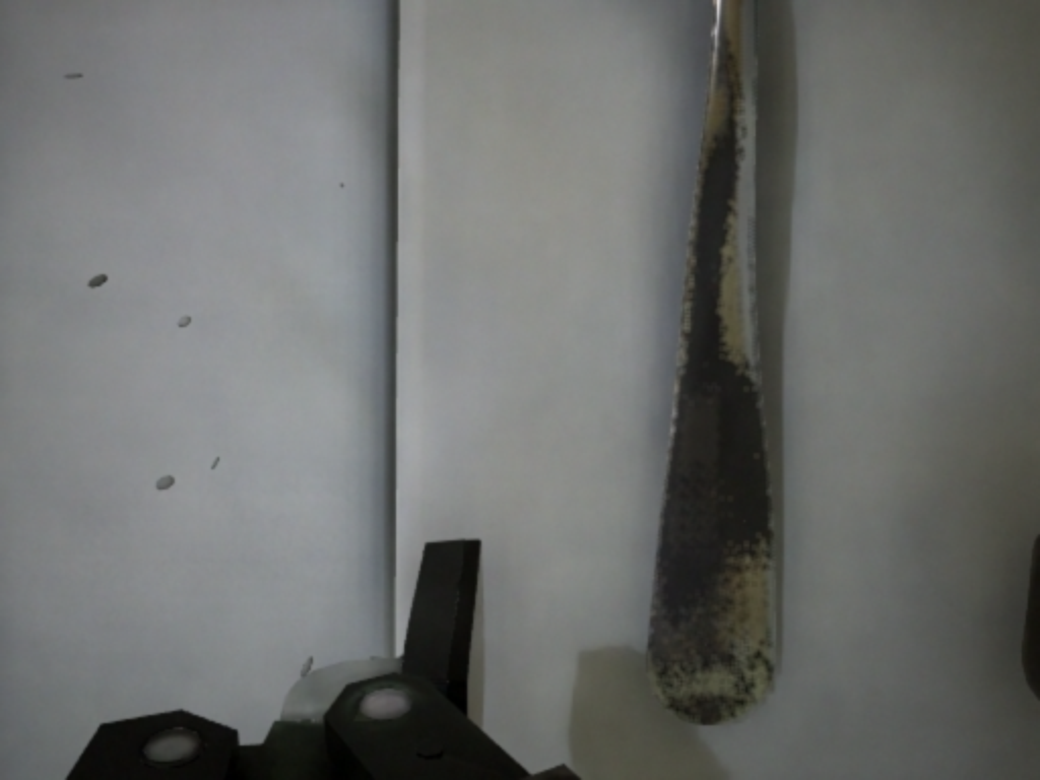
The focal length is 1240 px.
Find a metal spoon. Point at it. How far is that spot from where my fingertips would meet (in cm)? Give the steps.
Where the fingertips would meet: at (742, 579), depth ≈ 16.9 cm
Metal spoon: at (705, 557), depth ≈ 18.4 cm
Ahead = object depth − fingertip depth = 18.4 − 16.9 = 1.5 cm
Right of the fingertips ≈ -0.3 cm
Down from the fingertips ≈ -0.1 cm
Straight-line distance = √(ahead² + right² + down²) = √(1.5² + (-0.3)² + (-0.1)²) = 1.5 cm
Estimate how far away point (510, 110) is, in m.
0.183
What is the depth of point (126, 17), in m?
0.196
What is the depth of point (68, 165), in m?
0.197
